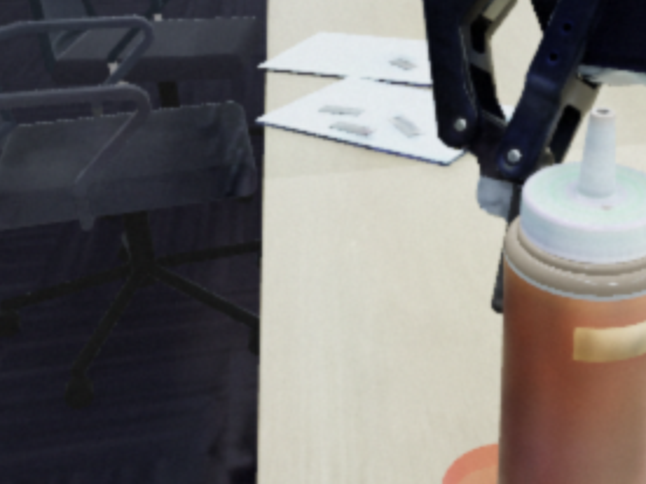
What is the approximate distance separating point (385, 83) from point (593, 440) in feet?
3.980

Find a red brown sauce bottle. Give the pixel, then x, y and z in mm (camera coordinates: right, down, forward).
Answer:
(558,452), at (64, 58, 267)

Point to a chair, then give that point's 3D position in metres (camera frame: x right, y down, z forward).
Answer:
(160,143), at (-0.334, -0.211, 2.151)

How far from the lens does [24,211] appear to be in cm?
197.6

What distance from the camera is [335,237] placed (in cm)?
103.3

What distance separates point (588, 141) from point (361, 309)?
26.34 inches

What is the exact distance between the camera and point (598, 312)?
0.789 ft

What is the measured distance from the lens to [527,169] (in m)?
0.268

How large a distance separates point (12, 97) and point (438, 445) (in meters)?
1.321

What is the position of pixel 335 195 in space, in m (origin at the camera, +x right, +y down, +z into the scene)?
(0.017, -0.054, 1.124)

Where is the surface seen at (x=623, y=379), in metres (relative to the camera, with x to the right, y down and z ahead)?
(0.079, 0.037, 0.252)

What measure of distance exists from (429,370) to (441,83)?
553mm

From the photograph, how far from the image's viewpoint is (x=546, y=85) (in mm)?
261

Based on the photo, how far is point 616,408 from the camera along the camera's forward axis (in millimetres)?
256

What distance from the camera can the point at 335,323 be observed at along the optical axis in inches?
34.93

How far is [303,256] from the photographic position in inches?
39.53
